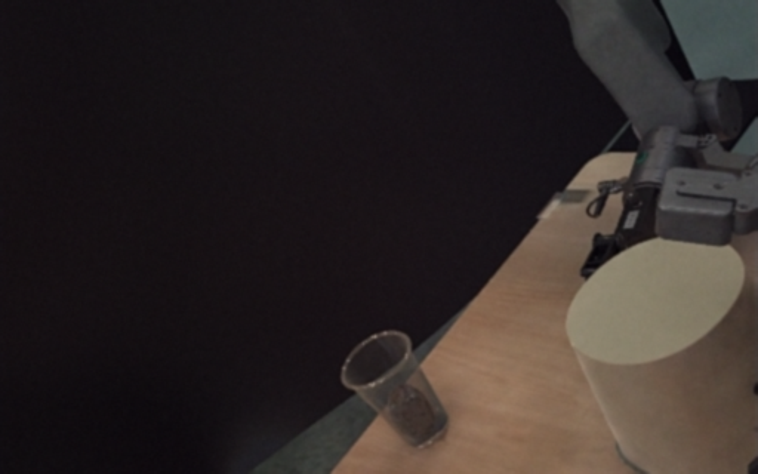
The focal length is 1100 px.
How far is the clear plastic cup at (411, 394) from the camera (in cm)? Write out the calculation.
Physical size ≈ 10.9 cm
Edges: (359, 345), (446, 427)
Size in the image = sqrt((446 - 359)^2 + (427 - 345)^2) = 120 px
Depth = focal length * physical size / size in the image = 1100 * 10.9 / 120 = 99.9 cm
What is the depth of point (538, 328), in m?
1.05
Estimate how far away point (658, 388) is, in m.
0.75
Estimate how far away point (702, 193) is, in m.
0.62
